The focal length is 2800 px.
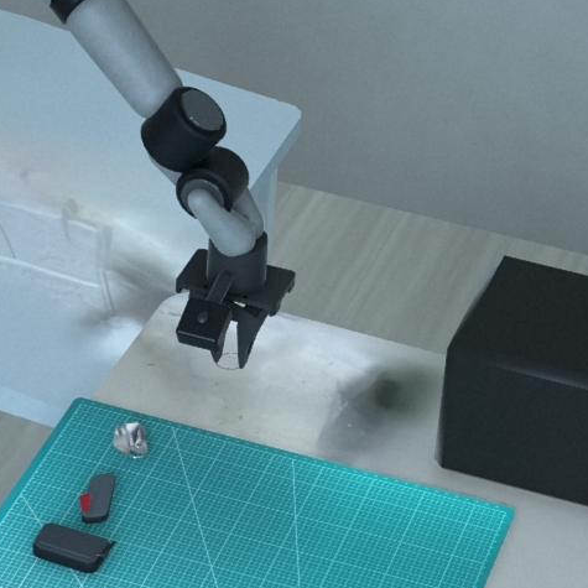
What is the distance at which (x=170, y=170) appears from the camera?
2613mm

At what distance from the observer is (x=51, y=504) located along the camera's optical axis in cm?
259.7

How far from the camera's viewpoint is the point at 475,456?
8.695 ft

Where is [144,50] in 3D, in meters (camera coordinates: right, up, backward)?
(-0.139, 0.227, -2.606)

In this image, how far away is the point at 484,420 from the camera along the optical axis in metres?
2.625

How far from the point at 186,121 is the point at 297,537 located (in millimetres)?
397

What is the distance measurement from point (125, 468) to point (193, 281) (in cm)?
19.0

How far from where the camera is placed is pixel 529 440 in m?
2.620

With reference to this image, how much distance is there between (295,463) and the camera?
2.673 m

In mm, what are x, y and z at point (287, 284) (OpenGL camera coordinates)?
(-6, 9, -2683)

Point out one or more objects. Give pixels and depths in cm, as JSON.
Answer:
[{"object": "dark grey rounded slab", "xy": [102, 498], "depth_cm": 259.4}, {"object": "dark case", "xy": [558, 390], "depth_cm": 257.9}, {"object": "black rounded case", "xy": [56, 537], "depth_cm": 253.4}]

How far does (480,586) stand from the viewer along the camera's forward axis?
2.541m

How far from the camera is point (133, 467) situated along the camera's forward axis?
2652mm

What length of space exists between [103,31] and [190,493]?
43.9 centimetres

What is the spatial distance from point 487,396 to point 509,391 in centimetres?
2.3
